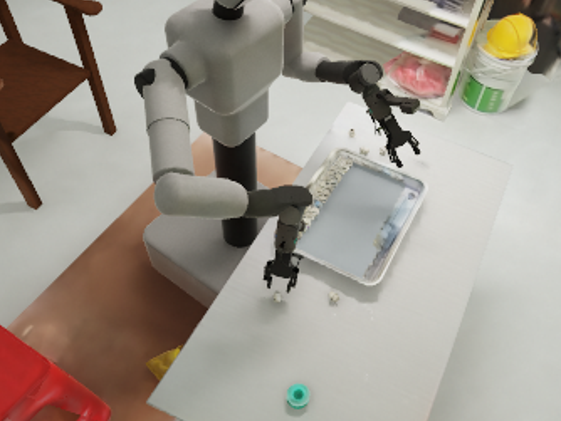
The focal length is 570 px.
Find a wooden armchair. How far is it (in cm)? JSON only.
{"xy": [22, 94], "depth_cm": 222.0}
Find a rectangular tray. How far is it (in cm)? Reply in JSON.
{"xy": [372, 190], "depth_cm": 183.3}
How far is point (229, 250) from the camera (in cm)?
206.2
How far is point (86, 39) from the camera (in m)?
2.242
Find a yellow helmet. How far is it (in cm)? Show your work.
Location: (513, 34)
Edge pixels: (498, 21), (533, 55)
Span in the image = √((533 − 498)² + (55 − 21)²) = 49 px
True span ≈ 24.0 cm
Depth = focal length × true span ÷ span in the image = 570 × 24.0 ÷ 49 = 279.2 cm
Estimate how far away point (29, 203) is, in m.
2.342
